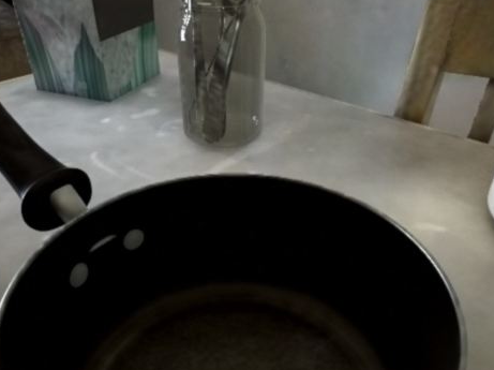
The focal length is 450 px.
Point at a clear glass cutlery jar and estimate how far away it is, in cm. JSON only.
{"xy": [231, 30], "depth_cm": 36.2}
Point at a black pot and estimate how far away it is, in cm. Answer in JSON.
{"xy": [322, 345], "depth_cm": 23.8}
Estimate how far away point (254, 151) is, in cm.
42.4
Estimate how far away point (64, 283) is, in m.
0.20
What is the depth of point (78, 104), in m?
0.52
